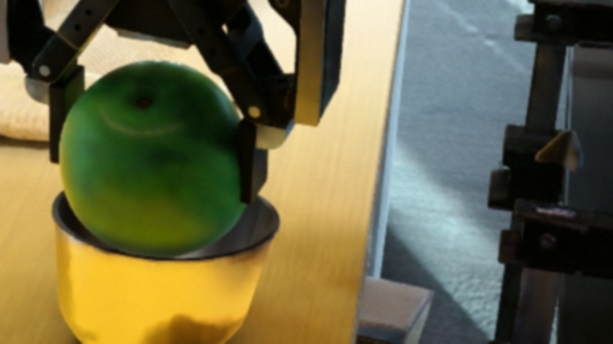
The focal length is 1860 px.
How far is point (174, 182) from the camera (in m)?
0.715
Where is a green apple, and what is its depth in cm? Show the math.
Location: (135, 175)
Edge pixels: (59, 165), (236, 154)
Size in pixels = √((236 - 59)² + (165 - 154)²) = 177 px
Real size ≈ 7.1 cm
Distance = focal length · real size / size in pixels = 1860 · 7.1 / 177 = 74.6 cm
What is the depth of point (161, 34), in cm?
71.9
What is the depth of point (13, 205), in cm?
89.2
